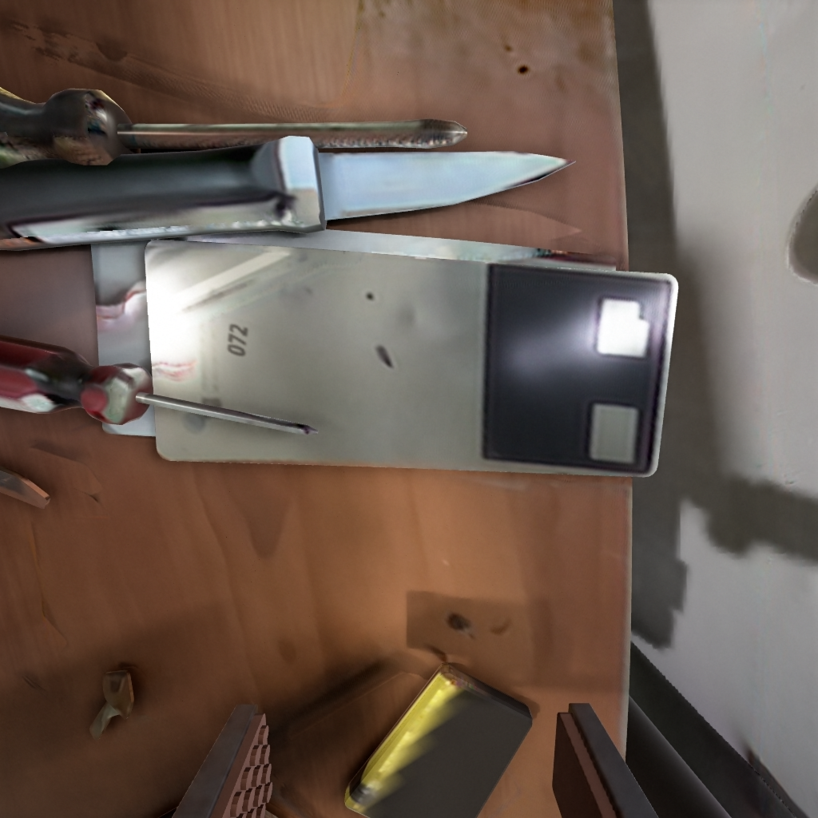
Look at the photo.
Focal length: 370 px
Along where the gripper points, the separation between its tips and the grey display panel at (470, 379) is 4 centimeters.
Between the red screwdriver at (108, 393) and the black handled knife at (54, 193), the end-of-arm tool is nearest to the red screwdriver.
Only counting the approach direction, the small scrap is forward of the fingertip plane by 4 centimeters.
Before approaching the grey display panel, the arm must first move 2 centimeters to the right and 8 centimeters up.
The Euclidean distance from the gripper fingertips to the spot at (462, 382) is 9 centimeters.
Along the tool axis, the spot at (109, 796) sits beyond the tool tip by 4 centimeters.
To center the spot at (109, 796) on the tool axis, the gripper moves 12 centimeters to the left and 8 centimeters down.
